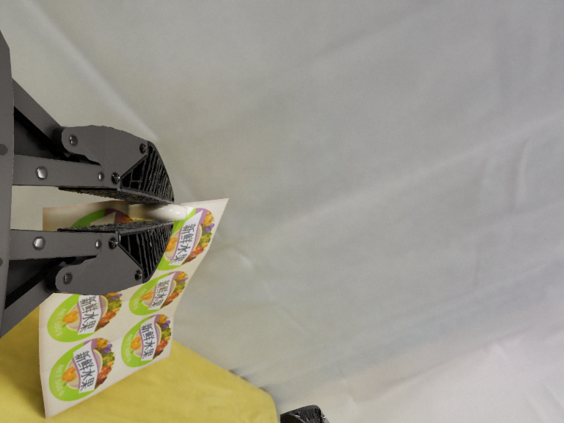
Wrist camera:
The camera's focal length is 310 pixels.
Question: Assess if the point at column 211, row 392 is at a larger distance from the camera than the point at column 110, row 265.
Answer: yes

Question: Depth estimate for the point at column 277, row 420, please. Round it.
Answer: 65 centimetres

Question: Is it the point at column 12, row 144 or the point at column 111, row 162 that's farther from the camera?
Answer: the point at column 111, row 162

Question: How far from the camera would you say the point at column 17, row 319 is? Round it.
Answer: 9 centimetres

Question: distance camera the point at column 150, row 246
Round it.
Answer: 15 centimetres

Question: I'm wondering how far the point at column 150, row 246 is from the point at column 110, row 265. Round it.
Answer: 3 centimetres

